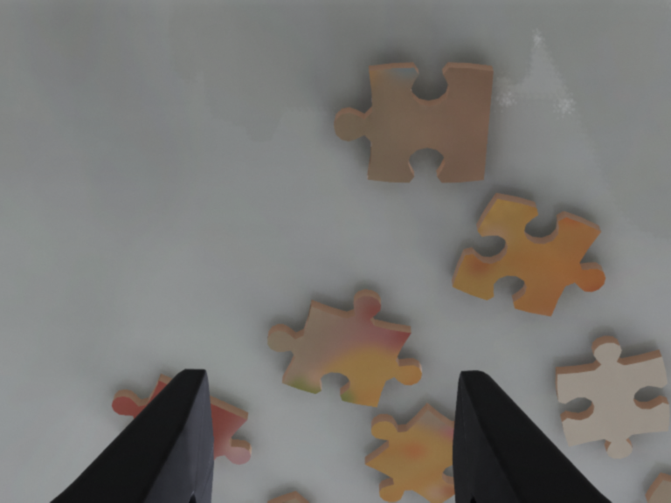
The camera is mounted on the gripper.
Question: How far apart are the jaw tips and the spot at [653, 489]? I need it in m.
Answer: 0.090 metres

Question: How much further along its pointing direction must the tool tip go to reach the level of the spot at [400, 449]? I need it in m.
Answer: 0.039 metres

Question: Is the spot at [620, 409] found on the right side of the jaws from the camera's view? (Y/N)
Answer: Y

Question: Estimate the left/right move needed to align the gripper with the spot at [400, 449]. I need it in m.
Answer: right by 0.012 metres

